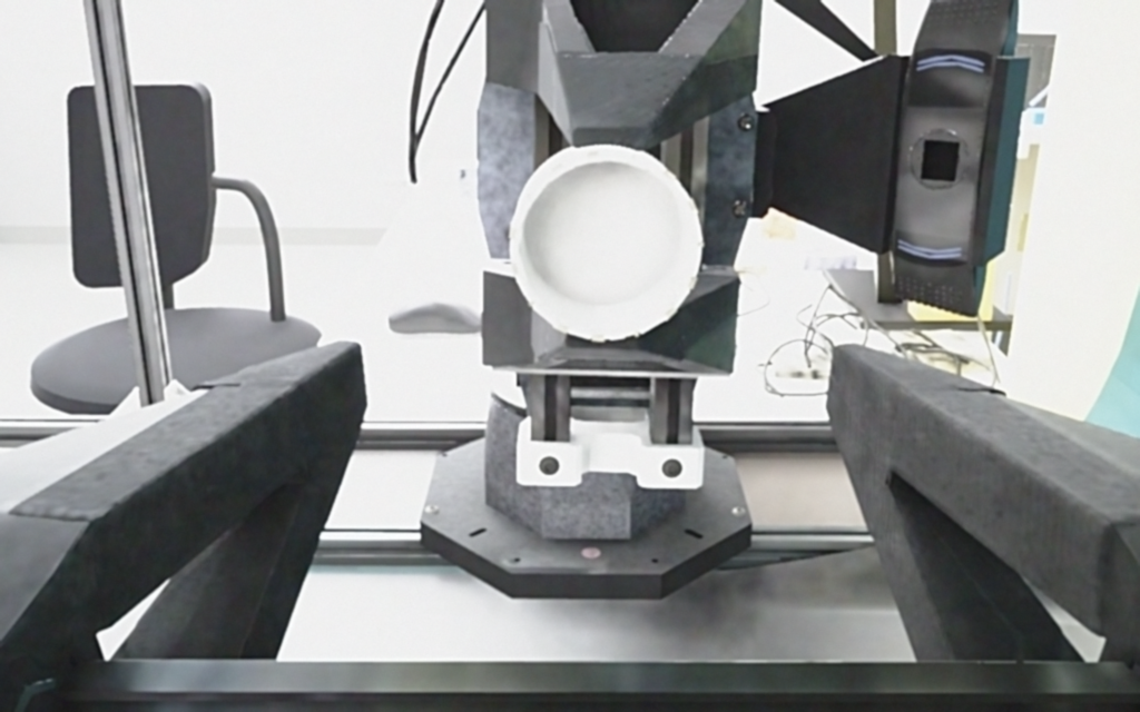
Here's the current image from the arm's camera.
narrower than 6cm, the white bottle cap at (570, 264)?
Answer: Yes
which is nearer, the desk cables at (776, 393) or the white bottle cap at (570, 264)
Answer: white bottle cap
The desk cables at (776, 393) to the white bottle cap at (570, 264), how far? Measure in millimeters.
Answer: 801
